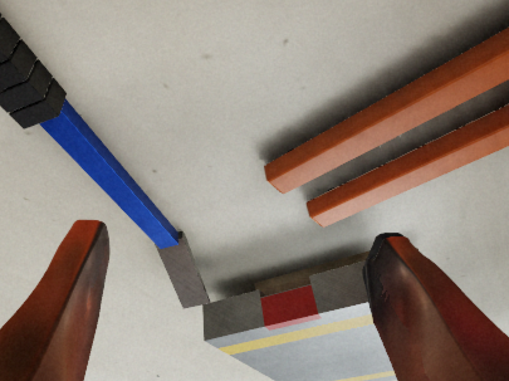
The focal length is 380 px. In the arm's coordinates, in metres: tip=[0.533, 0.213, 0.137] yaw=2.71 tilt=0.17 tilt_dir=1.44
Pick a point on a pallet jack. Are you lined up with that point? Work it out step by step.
Pallet jack: pixel (473, 72)
Spot straight below the gripper: (217, 122)
Offset right in the picture ≈ 0.089 m
Offset up in the picture ≈ 0.032 m
Picture right, in the arm's axes = (cos(yaw), sin(yaw)) = (cos(2.71), sin(2.71)) = (-0.908, 0.418)
Picture up, in the arm's axes = (-sin(yaw), cos(yaw)) = (-0.418, -0.908)
Move = offset right * picture right + offset up * picture up = 0.089 * (-0.908, 0.418) + 0.032 * (-0.418, -0.908) = (-0.094, 0.008) m
Target = tip + move = (0.533, 0.213) + (-0.094, 0.008) = (0.439, 0.221) m
Distance to move = sqrt((-0.094)^2 + 0.008^2) = 0.094 m
Lined up (within 0.02 m)? 0.094 >= 0.02, so no
